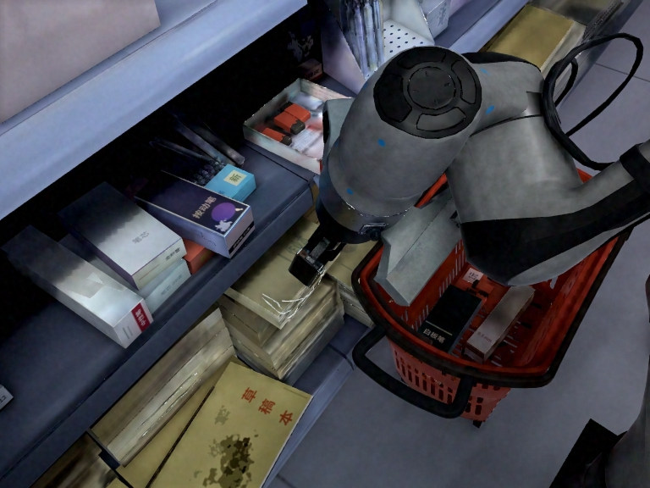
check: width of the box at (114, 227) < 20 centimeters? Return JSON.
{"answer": true}

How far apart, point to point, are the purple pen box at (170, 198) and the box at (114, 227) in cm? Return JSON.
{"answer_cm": 6.9}

